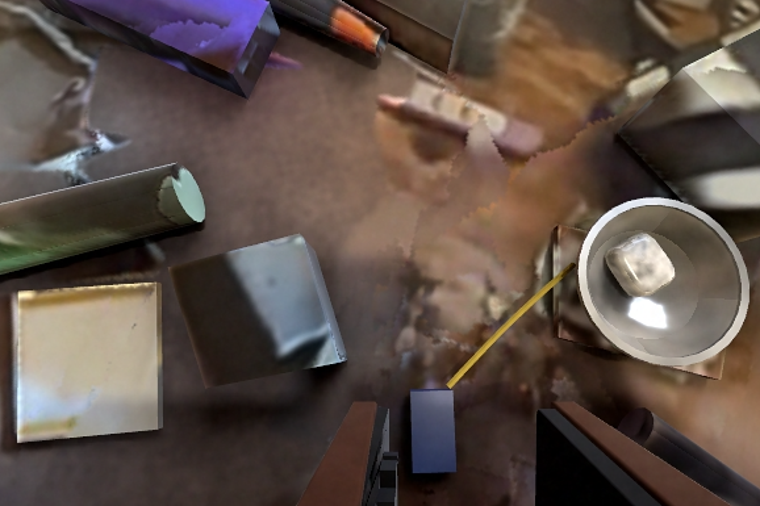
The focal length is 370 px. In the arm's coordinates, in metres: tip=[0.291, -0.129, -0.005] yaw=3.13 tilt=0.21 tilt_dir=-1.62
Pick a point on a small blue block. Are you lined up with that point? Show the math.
Small blue block: pixel (427, 452)
Where the gripper would land: (449, 447)
Offset right in the picture ~ -0.005 m
Offset up in the picture ~ -0.001 m
Picture right, in the arm's axes = (cos(yaw), sin(yaw)) = (cos(3.13), sin(3.13)) = (-1.000, 0.012)
Picture up, in the arm's axes = (-sin(yaw), cos(yaw)) = (-0.012, -1.000)
Move = offset right * picture right + offset up * picture up = -0.005 * (-1.000, 0.012) + (-0.001) * (-0.012, -1.000) = (0.005, 0.001) m
New position = tip + move = (0.291, -0.129) + (0.005, 0.001) = (0.296, -0.128) m
Distance to move = sqrt(0.005**2 + 0.001**2) = 0.005 m
Lined up (within 0.02 m)? 0.005 < 0.02, so yes
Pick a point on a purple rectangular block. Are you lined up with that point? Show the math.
Purple rectangular block: pixel (221, 42)
Where the gripper would land: (449, 447)
Offset right in the picture ~ -0.057 m
Offset up in the picture ~ 0.100 m
Picture right, in the arm's axes = (cos(yaw), sin(yaw)) = (cos(3.13), sin(3.13)) = (-1.000, 0.012)
Picture up, in the arm's axes = (-sin(yaw), cos(yaw)) = (-0.012, -1.000)
Move = offset right * picture right + offset up * picture up = -0.057 * (-1.000, 0.012) + 0.100 * (-0.012, -1.000) = (0.056, -0.101) m
New position = tip + move = (0.291, -0.129) + (0.056, -0.101) = (0.347, -0.230) m
Distance to move = sqrt(0.056**2 + (-0.101)**2) = 0.115 m
Lined up (within 0.02 m)? 0.115 >= 0.02, so no
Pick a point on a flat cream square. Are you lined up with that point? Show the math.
Flat cream square: pixel (87, 376)
Where the gripper would land: (449, 447)
Offset right in the picture ~ -0.087 m
Offset up in the picture ~ 0.016 m
Picture right, in the arm's axes = (cos(yaw), sin(yaw)) = (cos(3.13), sin(3.13)) = (-1.000, 0.012)
Picture up, in the arm's axes = (-sin(yaw), cos(yaw)) = (-0.012, -1.000)
Move = offset right * picture right + offset up * picture up = -0.087 * (-1.000, 0.012) + 0.016 * (-0.012, -1.000) = (0.087, -0.017) m
New position = tip + move = (0.291, -0.129) + (0.087, -0.017) = (0.378, -0.146) m
Distance to move = sqrt(0.087**2 + (-0.017)**2) = 0.089 m
Lined up (within 0.02 m)? 0.089 >= 0.02, so no
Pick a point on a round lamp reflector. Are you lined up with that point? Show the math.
Round lamp reflector: pixel (660, 264)
Where the gripper would land: (449, 447)
Offset right in the picture ~ 0.049 m
Offset up in the picture ~ 0.042 m
Picture right, in the arm's axes = (cos(yaw), sin(yaw)) = (cos(3.13), sin(3.13)) = (-1.000, 0.012)
Picture up, in the arm's axes = (-sin(yaw), cos(yaw)) = (-0.012, -1.000)
Move = offset right * picture right + offset up * picture up = 0.049 * (-1.000, 0.012) + 0.042 * (-0.012, -1.000) = (-0.050, -0.041) m
New position = tip + move = (0.291, -0.129) + (-0.050, -0.041) = (0.241, -0.170) m
Distance to move = sqrt((-0.050)**2 + (-0.041)**2) = 0.065 m
Lined up (within 0.02 m)? 0.065 >= 0.02, so no
